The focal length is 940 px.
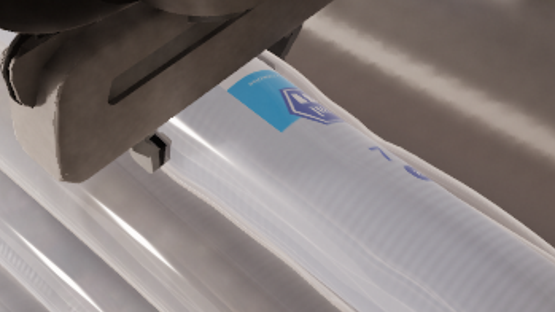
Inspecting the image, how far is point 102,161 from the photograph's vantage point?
423 millimetres

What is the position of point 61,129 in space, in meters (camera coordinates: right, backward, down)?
(-0.087, -0.387, -0.011)

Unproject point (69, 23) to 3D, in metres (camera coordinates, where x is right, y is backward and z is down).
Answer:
(-0.062, -0.284, -0.040)

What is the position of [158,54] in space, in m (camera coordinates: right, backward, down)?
(-0.051, -0.409, -0.044)

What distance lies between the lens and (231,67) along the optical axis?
0.456 metres

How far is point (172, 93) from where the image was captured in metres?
0.431

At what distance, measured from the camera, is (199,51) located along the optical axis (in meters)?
0.427

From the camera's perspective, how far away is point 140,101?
41.6 centimetres

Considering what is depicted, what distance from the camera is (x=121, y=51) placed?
38.3cm

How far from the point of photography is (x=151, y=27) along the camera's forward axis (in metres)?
0.389

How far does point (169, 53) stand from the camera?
0.414 meters

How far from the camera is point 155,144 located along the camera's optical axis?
18.73 inches
